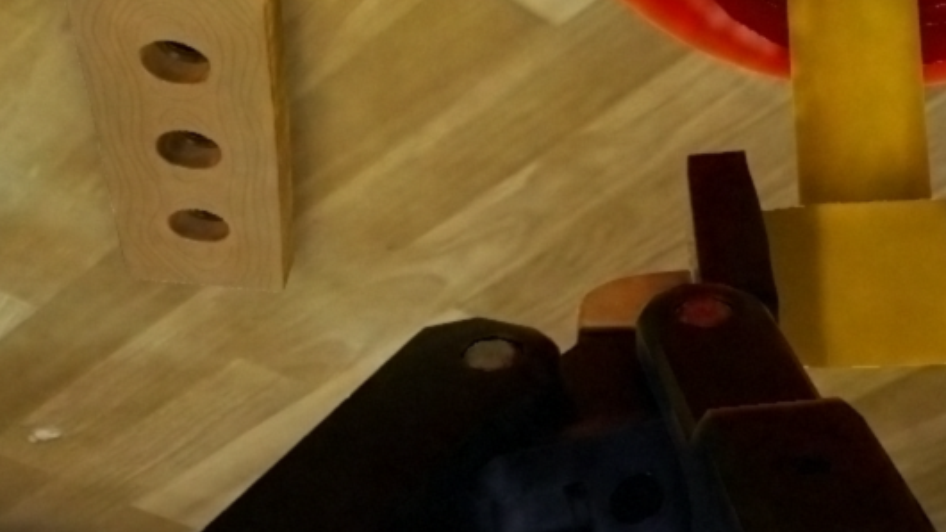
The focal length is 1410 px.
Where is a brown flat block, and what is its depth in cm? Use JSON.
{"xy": [232, 79], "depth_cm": 30.5}
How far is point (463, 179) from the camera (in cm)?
34.9
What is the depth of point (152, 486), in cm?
47.1
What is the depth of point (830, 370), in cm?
41.4
